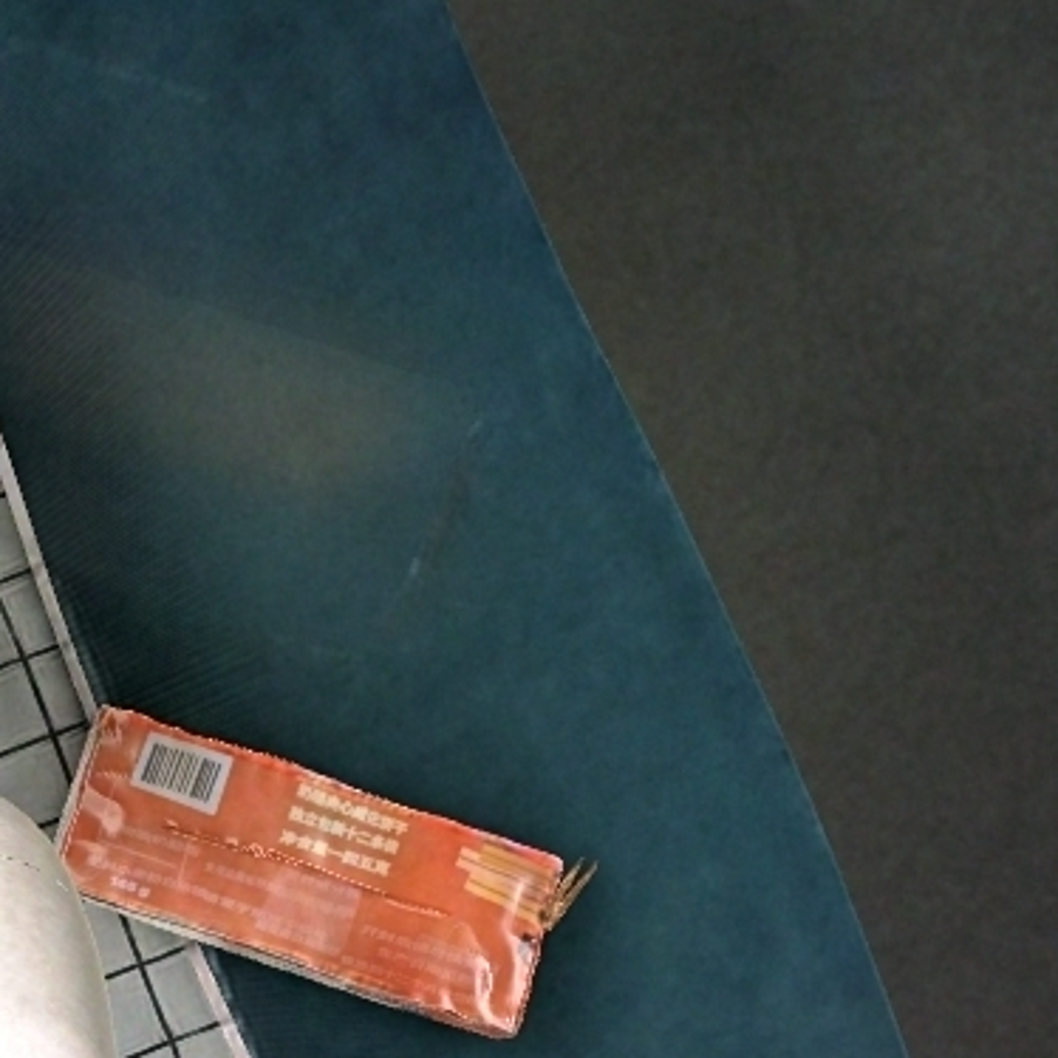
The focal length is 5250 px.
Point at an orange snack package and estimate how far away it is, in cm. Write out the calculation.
Position in the image: (213, 816)
Endpoints: (67, 796), (539, 948)
Size in pixels = √((539 − 67)² + (948 − 796)²) = 496 px
True size ≈ 22.3 cm
Distance from the camera = focal length × true size ÷ size in pixels = 5250 × 22.3 ÷ 496 = 236.0 cm
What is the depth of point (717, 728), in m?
2.425
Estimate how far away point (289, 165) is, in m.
2.474
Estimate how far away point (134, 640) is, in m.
2.434
